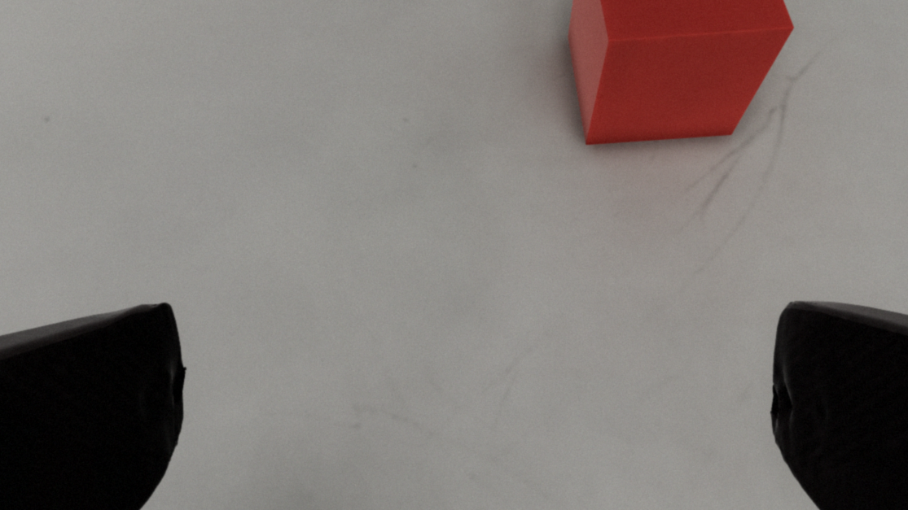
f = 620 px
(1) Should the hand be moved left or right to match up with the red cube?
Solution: Right, judging by the image.
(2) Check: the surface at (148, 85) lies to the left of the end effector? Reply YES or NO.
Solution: YES
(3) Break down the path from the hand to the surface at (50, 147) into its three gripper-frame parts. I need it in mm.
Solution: Estimate: 151 mm to the left, 25 mm up and 138 mm forward.
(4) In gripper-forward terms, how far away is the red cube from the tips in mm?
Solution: Still 94 mm.
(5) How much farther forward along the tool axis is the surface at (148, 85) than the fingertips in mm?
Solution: That'd be 154 mm.
